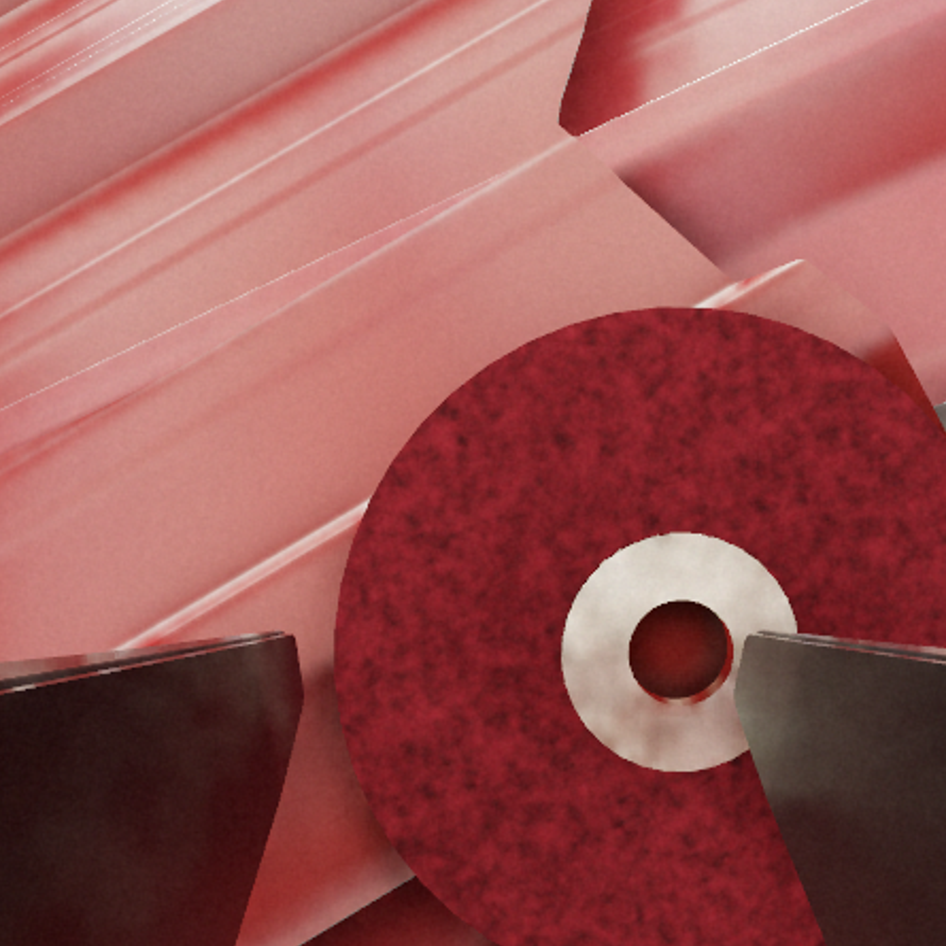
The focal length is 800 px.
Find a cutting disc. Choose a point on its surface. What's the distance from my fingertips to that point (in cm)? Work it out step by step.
Where the fingertips would meet: pixel (519, 662), depth ≈ 10.1 cm
Cutting disc: pixel (738, 451), depth ≈ 12.1 cm
Forward = object depth − fingertip depth = 12.1 − 10.1 = 2.0 cm
Right of the fingertips ≈ 3.4 cm
Down from the fingertips ≈ -2.5 cm
Distance = √(forward² + right² + down²) = √(2.0² + 3.4² + (-2.5)²) = 4.7 cm
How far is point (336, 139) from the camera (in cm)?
26.1
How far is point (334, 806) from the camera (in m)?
0.124
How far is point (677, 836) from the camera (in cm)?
12.1
